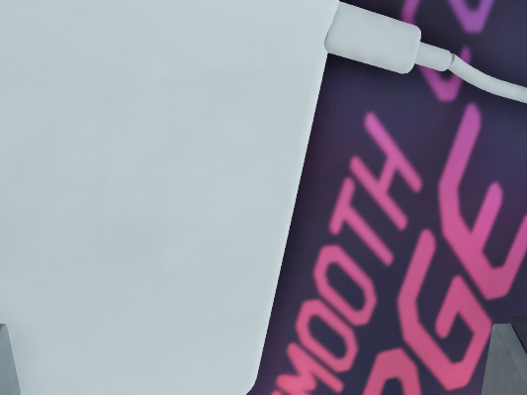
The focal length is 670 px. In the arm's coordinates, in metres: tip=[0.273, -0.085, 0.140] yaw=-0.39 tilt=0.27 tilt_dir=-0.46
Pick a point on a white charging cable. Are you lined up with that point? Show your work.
White charging cable: pixel (487, 80)
Spot straight below the gripper: (209, 250)
Offset right in the image ≈ 0.073 m
Offset up in the image ≈ 0.035 m
Image right, in the arm's axes = (cos(yaw), sin(yaw)) = (cos(-0.39), sin(-0.39)) = (0.925, -0.380)
Image up, in the arm's axes = (-sin(yaw), cos(yaw)) = (0.380, 0.925)
Move = offset right · image right + offset up · image up = 0.073 · (0.925, -0.380) + 0.035 · (0.380, 0.925) = (0.081, 0.005) m
Goal = tip + move = (0.273, -0.085) + (0.081, 0.005) = (0.354, -0.080) m
Distance to move = √(0.081² + 0.005²) = 0.081 m
Lined up (within 0.02 m)? 0.081 ≥ 0.02, so no
